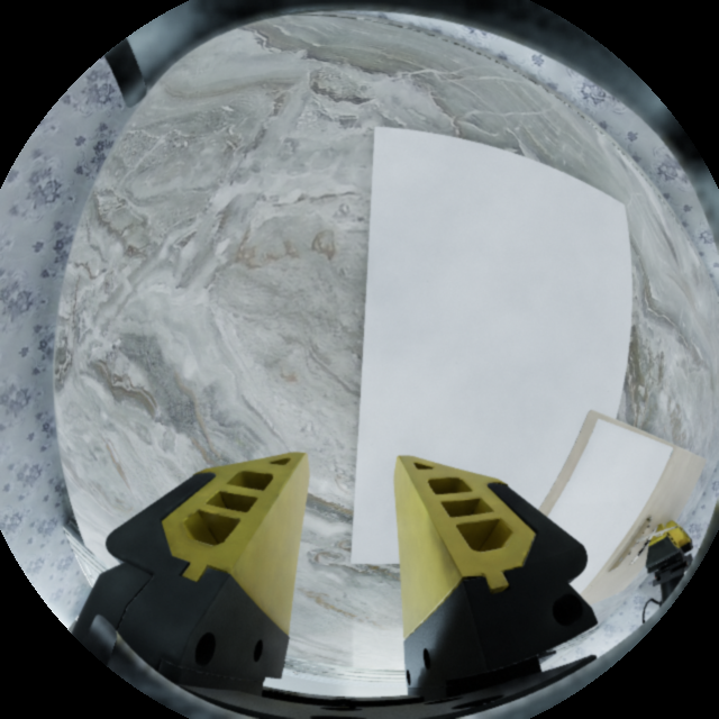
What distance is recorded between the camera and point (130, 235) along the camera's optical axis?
132mm

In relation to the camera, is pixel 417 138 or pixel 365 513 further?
pixel 365 513

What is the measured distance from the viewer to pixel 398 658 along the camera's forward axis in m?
0.209

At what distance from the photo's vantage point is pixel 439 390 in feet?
0.479

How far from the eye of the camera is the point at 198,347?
14.5cm

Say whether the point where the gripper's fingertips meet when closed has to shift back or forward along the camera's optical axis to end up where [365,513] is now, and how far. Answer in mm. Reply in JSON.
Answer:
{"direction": "forward", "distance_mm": 65}

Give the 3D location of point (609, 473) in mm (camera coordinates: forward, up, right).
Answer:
(157, -102, 223)

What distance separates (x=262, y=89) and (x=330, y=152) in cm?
8.7

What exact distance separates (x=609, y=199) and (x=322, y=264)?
22.8 centimetres

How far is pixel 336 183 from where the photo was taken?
0.428 feet

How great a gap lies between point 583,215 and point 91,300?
0.373 metres

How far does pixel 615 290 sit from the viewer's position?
0.443 ft

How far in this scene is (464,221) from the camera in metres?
0.131

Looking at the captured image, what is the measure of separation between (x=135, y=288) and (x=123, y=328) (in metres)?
0.031

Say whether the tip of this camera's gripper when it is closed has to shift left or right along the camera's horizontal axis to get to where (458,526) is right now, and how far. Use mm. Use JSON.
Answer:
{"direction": "right", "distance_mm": 23}

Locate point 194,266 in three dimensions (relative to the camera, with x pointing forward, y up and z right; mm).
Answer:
(137, 55, -99)

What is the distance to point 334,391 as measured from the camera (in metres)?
0.148

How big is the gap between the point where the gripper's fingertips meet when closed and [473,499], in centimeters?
4.9

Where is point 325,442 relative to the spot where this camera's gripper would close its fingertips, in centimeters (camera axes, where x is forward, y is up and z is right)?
(5.9, -1.0, -1.7)

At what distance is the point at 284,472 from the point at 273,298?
99 millimetres

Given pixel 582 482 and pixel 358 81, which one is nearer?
pixel 358 81

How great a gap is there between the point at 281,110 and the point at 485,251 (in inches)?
6.23

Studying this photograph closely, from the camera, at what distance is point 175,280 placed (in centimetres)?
13.8

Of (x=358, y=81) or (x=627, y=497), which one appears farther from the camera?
(x=627, y=497)

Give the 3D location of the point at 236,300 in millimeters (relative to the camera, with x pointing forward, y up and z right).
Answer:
(141, 33, -69)
